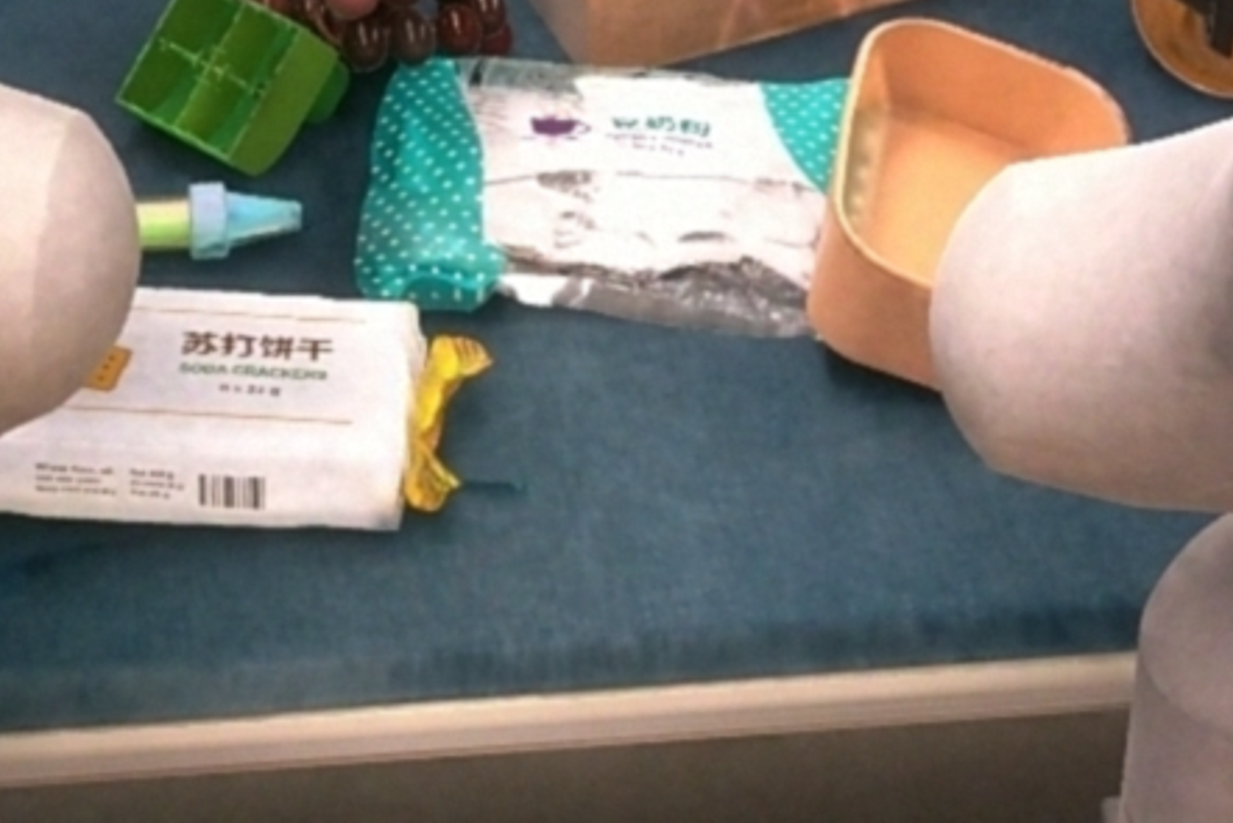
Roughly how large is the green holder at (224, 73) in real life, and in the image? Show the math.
Real span ≈ 7.7 cm
Edge pixels: (153, 35), (315, 122)
Span in the image = √((315 - 153)² + (122 - 35)²) = 184 px
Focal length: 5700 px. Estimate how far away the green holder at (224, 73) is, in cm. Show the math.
Distance from the camera = focal length · real span / span in the image = 5700 · 7.7 / 184 = 238.5 cm
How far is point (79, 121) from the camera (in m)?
1.731
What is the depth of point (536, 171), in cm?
228.3
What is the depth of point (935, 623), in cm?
214.5
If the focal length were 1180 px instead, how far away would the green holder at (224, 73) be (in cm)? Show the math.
Distance from the camera = focal length · real span / span in the image = 1180 · 7.7 / 184 = 49.4 cm
